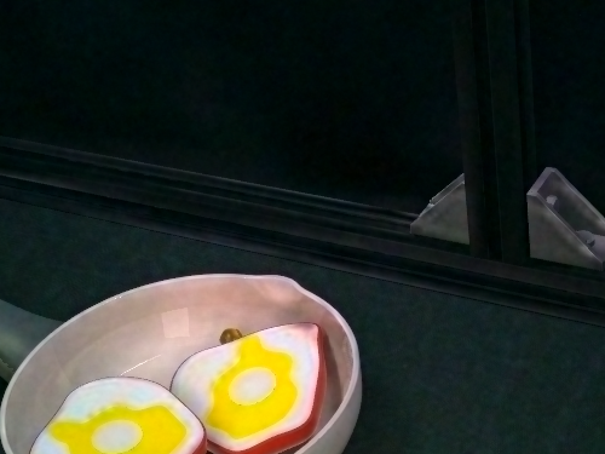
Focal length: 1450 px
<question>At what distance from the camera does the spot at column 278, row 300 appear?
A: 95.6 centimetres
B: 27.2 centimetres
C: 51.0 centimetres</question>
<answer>C</answer>
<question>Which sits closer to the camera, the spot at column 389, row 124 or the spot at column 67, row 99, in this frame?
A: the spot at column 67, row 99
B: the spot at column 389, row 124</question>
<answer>B</answer>
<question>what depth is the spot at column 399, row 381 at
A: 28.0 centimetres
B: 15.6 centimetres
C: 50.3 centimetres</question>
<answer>C</answer>
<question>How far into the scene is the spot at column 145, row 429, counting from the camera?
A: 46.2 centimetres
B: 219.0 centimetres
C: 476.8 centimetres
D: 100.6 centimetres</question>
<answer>A</answer>
